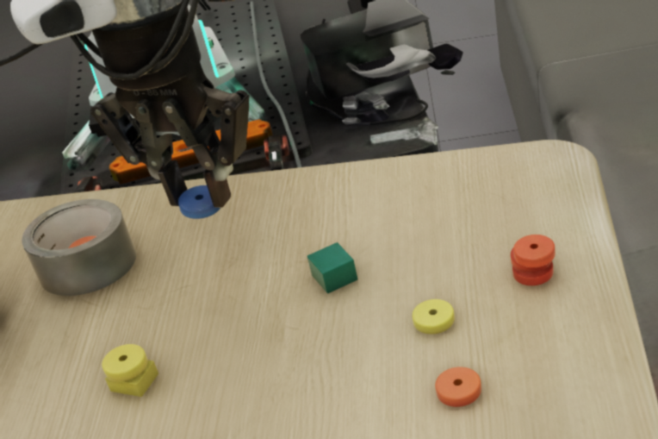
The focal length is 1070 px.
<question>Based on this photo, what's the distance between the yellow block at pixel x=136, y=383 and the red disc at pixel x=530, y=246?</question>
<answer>approximately 35.7 centimeters</answer>
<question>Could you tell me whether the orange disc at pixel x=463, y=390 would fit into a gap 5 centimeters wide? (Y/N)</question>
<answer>Y</answer>
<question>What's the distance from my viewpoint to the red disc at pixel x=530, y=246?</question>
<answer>approximately 94.6 centimeters</answer>
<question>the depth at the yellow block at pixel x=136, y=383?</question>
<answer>approximately 89.2 centimeters</answer>
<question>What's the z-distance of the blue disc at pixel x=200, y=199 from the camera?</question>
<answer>approximately 92.2 centimeters</answer>
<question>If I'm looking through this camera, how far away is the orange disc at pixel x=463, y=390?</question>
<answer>approximately 84.8 centimeters</answer>
